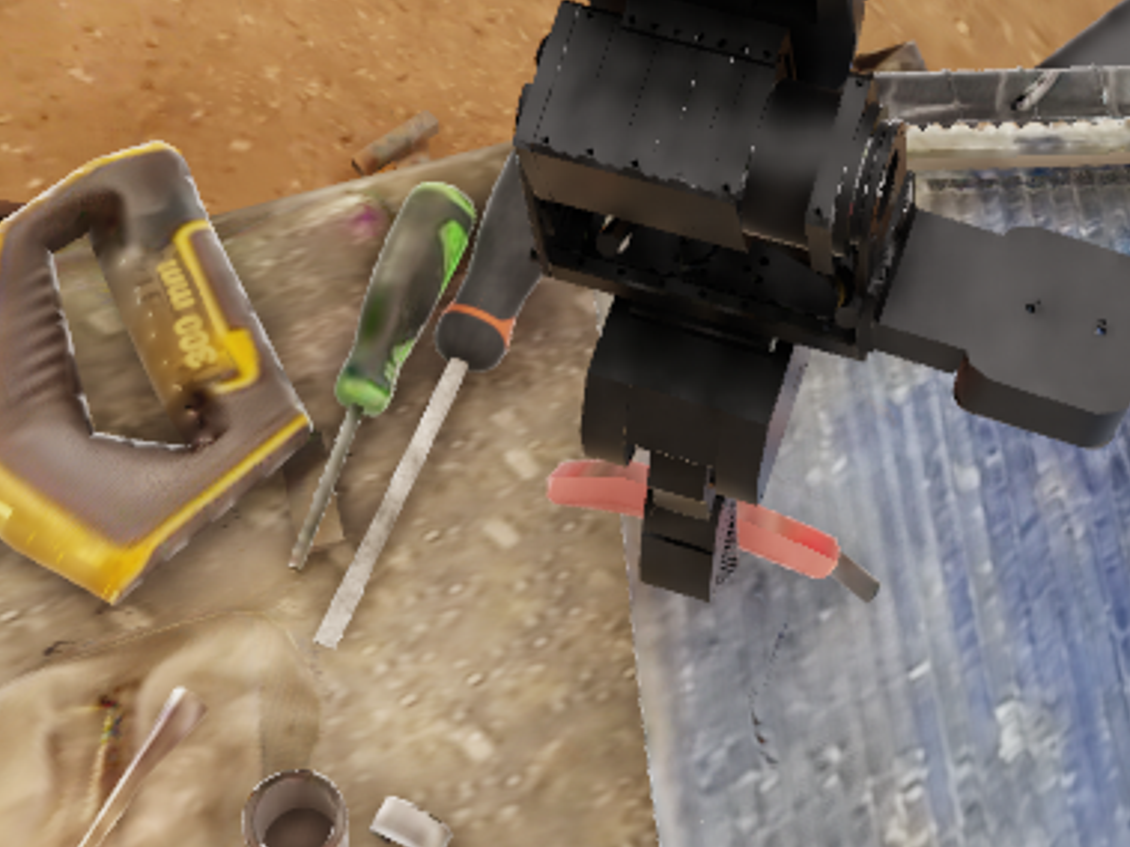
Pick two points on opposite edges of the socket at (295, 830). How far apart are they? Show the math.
Actual span: about 3.5 cm
Endpoints: (242, 830), (345, 830)
Apparent span = 345 - 242 = 103 px
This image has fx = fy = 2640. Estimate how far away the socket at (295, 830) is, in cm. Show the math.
Distance = focal length * actual span / apparent span = 2640 * 3.5 / 103 = 89.7 cm
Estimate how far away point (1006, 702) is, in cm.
94.4
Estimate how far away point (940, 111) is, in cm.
104.9
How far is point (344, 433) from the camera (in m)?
1.005
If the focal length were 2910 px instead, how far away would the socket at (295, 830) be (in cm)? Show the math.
Distance = focal length * actual span / apparent span = 2910 * 3.5 / 103 = 98.9 cm
